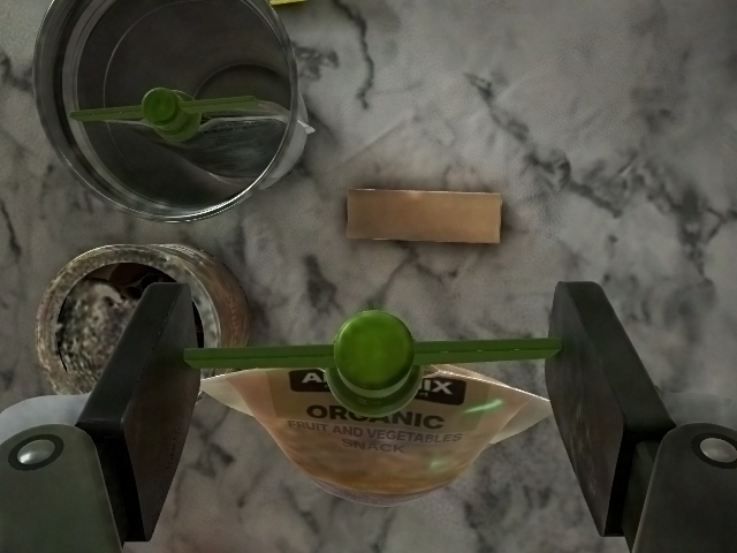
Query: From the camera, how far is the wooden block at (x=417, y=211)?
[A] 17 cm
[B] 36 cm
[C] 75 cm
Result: B
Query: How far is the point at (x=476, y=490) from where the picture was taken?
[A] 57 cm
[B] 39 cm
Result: B
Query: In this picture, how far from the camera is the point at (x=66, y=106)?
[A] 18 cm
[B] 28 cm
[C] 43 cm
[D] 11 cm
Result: B
